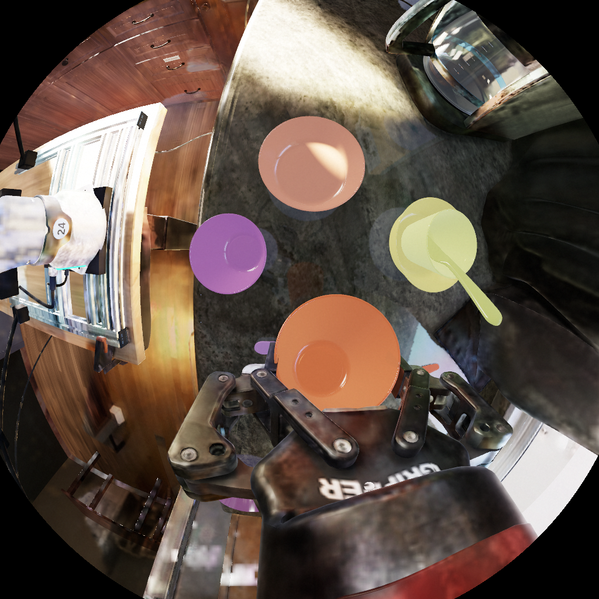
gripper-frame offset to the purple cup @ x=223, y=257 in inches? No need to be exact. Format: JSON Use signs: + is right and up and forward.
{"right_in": -5, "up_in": 2, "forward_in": 6}
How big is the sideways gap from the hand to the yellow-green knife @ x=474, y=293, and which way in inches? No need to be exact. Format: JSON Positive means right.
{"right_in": 6}
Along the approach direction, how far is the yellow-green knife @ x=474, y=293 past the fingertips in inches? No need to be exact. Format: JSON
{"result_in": 1}
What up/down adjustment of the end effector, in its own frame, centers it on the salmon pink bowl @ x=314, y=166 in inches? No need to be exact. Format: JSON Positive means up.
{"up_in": 7}
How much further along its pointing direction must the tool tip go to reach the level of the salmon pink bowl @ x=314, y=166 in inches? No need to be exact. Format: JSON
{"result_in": 6}
